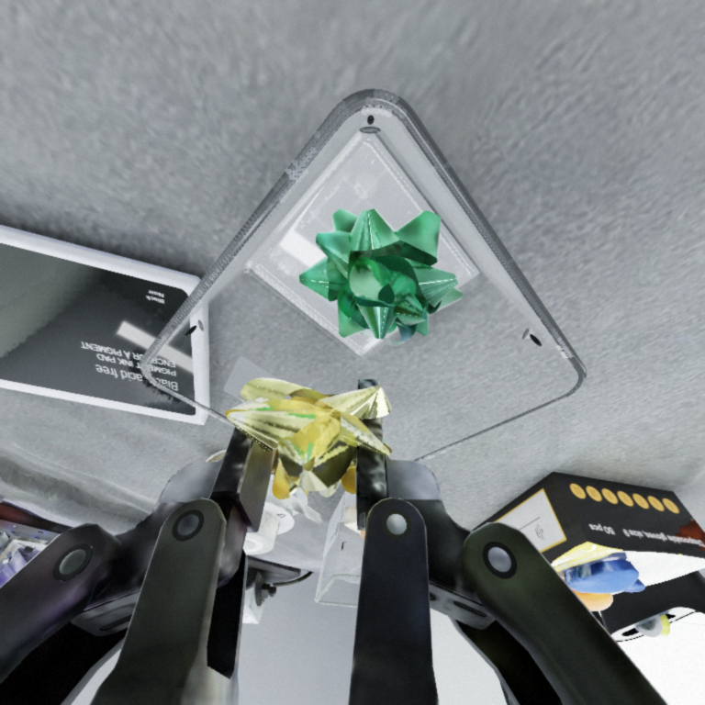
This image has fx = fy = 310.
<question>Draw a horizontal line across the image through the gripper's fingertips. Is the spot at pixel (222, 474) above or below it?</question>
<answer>below</answer>
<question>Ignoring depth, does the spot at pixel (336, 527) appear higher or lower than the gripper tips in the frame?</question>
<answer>lower</answer>
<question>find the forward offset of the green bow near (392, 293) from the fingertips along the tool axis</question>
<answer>5.6 centimetres</answer>
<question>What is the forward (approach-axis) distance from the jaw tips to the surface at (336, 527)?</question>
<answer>4.7 centimetres</answer>
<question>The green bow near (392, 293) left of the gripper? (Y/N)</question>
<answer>N</answer>
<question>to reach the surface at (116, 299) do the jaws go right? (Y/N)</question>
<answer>N</answer>
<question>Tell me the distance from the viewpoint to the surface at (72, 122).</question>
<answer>11.8 centimetres</answer>
